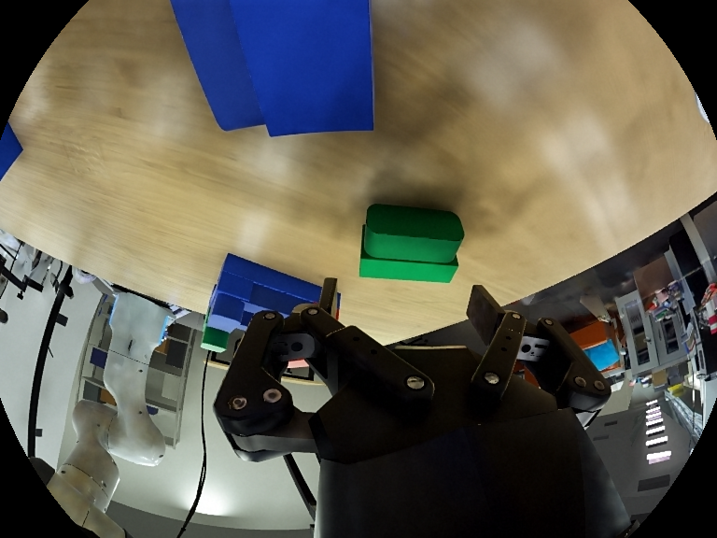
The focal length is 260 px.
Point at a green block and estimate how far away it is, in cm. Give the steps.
Location: (387, 244)
Opposite edges: (361, 239), (459, 247)
Apparent span = sqrt((459 - 361)^2 + (247 - 239)^2) = 98 px
Physical span ≈ 6.1 cm
Depth = focal length * physical span / apparent span = 260 * 6.1 / 98 = 16.2 cm
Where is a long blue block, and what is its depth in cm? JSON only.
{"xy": [222, 310], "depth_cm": 20.2}
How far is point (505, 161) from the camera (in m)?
0.118
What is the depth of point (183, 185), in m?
0.145
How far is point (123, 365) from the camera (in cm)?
37.7
